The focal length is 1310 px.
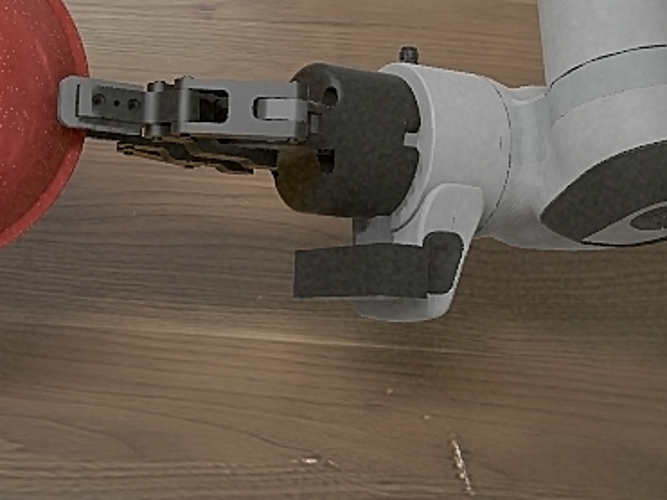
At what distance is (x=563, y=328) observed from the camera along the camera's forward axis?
0.805 metres

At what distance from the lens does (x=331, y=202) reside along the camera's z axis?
632 mm

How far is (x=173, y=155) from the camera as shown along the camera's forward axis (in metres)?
0.623

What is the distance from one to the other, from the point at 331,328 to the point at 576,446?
0.158 m

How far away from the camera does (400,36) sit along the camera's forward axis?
90.1 cm

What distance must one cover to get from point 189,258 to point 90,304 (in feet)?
0.218

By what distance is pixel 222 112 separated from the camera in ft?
1.978

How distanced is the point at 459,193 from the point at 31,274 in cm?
27.1

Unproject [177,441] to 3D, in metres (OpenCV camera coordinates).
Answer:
(-0.087, 0.106, 0.726)

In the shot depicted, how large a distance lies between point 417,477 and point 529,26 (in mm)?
352

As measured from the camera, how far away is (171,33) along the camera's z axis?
0.870 metres

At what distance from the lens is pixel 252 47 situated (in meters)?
0.875

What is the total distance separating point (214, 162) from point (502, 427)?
250 millimetres

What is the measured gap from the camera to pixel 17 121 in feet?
1.815

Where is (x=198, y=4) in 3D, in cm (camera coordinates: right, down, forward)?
(-9.2, -16.7, 88.6)

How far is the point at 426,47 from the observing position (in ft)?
2.951

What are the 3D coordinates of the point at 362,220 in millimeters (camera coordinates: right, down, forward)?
(15, -15, 666)

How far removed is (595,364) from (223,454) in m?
0.234
